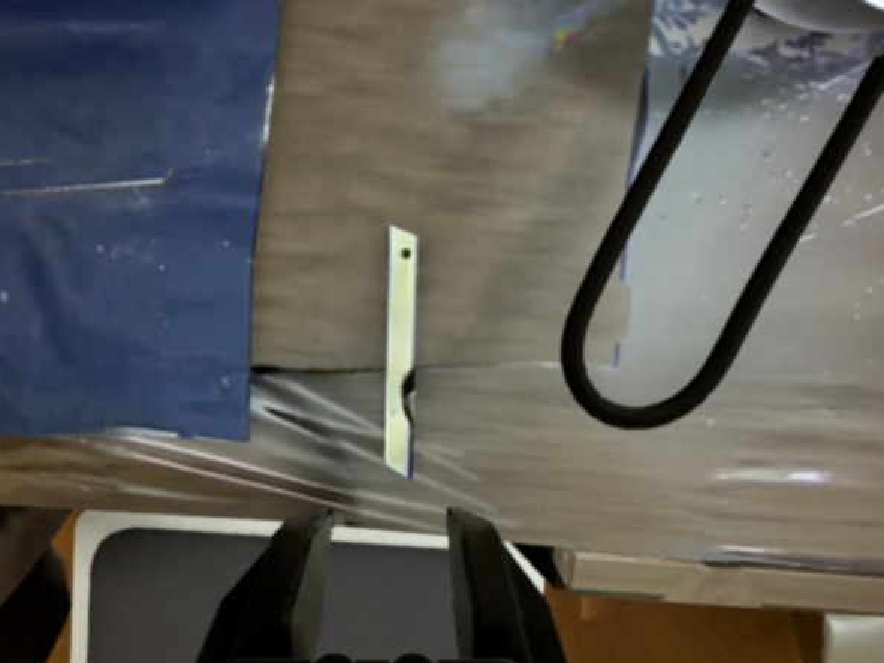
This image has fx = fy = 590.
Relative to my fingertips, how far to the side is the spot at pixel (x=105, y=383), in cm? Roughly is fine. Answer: left 10
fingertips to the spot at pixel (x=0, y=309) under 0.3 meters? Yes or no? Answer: Yes.
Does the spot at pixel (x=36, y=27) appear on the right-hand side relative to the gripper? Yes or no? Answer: No.
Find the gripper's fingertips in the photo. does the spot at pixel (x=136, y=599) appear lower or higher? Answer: Lower.
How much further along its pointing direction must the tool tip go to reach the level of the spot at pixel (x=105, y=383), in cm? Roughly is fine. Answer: 5
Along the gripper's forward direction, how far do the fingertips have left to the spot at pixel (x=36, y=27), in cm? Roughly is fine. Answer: 7
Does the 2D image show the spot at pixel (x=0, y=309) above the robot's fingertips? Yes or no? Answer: Yes.
